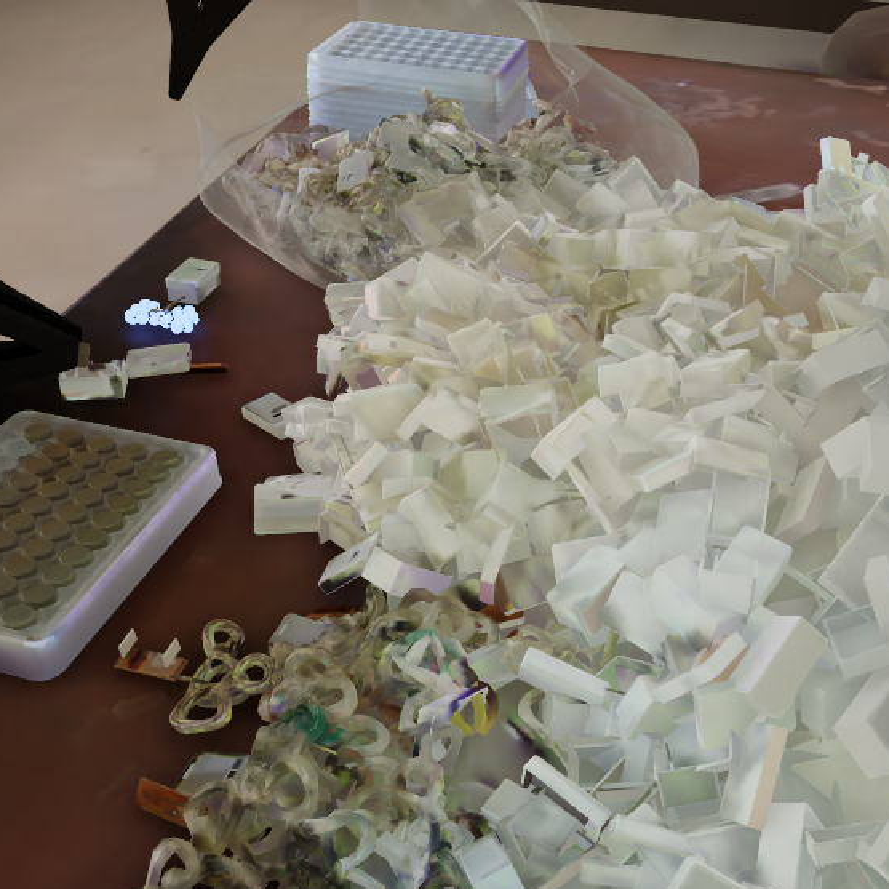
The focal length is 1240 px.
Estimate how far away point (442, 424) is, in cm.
47.0
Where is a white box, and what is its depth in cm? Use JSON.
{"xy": [109, 382], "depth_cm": 56.7}
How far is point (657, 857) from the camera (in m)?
0.346
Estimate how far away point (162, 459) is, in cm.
50.9
